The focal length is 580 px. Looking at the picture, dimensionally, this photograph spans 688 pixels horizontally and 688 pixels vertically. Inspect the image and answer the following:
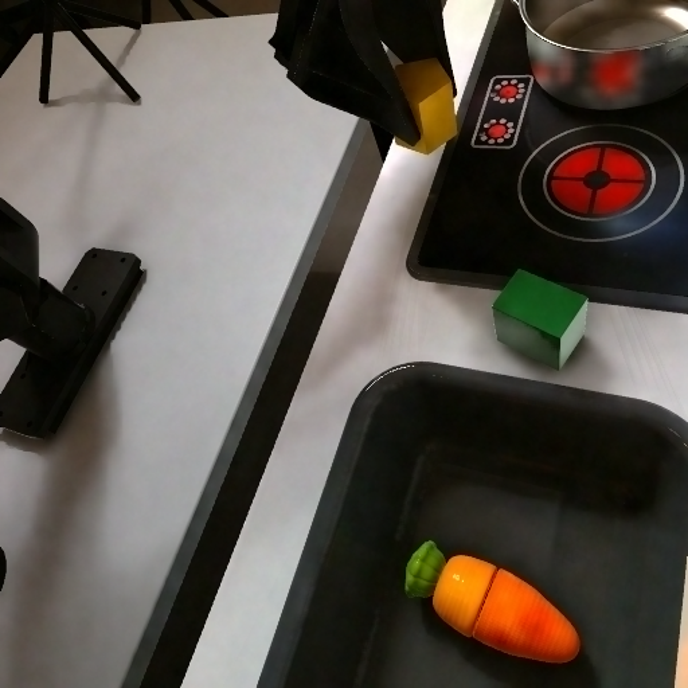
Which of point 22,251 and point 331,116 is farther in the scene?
point 331,116

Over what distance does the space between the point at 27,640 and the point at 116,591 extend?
80 mm

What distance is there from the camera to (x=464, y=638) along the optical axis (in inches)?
12.38

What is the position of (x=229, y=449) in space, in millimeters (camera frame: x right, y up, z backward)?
(-96, -88, -489)

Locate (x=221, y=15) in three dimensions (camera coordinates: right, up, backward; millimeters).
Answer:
(-240, 640, -1136)

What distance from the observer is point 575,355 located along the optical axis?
1.004ft

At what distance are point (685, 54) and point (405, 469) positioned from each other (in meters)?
0.287

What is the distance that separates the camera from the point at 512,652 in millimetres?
284

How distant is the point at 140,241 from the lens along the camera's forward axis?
62.6cm

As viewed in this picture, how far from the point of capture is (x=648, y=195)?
0.333m

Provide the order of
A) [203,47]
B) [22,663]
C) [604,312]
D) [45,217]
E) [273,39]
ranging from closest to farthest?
[604,312], [273,39], [22,663], [45,217], [203,47]

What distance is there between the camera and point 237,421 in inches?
19.41

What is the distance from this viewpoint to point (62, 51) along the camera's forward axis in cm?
88.1

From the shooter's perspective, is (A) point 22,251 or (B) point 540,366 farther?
(A) point 22,251

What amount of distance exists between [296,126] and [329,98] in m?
0.302

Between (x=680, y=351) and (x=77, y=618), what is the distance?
452 mm

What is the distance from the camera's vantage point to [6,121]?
833 mm
